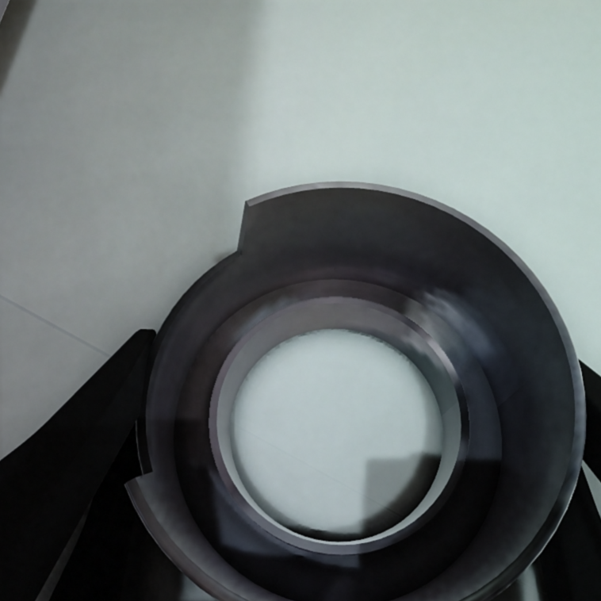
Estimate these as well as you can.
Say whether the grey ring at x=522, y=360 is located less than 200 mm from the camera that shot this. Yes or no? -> Yes
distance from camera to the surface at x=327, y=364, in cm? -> 12.4 cm
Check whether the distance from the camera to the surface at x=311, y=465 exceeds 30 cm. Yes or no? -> No
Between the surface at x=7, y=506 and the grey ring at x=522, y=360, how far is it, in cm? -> 8.1 cm
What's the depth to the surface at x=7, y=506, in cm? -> 6.2 cm
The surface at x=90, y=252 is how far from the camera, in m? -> 0.137 m
